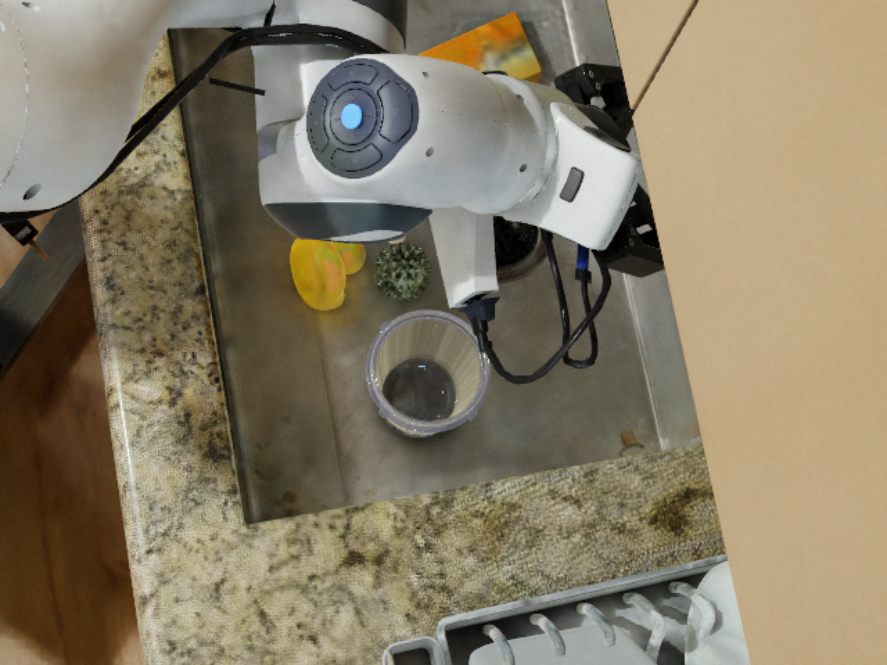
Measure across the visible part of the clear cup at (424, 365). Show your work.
Physical size: about 10.3 cm
Opposite edges: (403, 314), (451, 428)
Apparent size = sqrt((451 - 403)^2 + (428 - 314)^2) = 124 px
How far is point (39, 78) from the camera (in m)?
0.760
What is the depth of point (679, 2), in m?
0.604
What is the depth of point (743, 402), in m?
0.604
